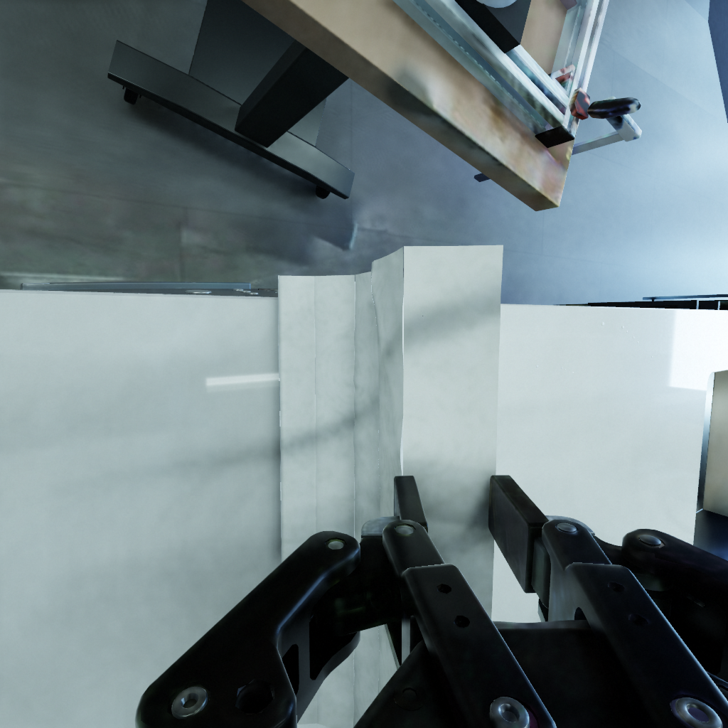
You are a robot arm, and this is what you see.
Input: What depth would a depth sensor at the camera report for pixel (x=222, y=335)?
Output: 246 mm.
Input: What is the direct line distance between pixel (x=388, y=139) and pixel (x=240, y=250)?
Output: 587 mm.
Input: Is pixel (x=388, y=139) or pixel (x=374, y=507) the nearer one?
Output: Pixel (x=374, y=507).
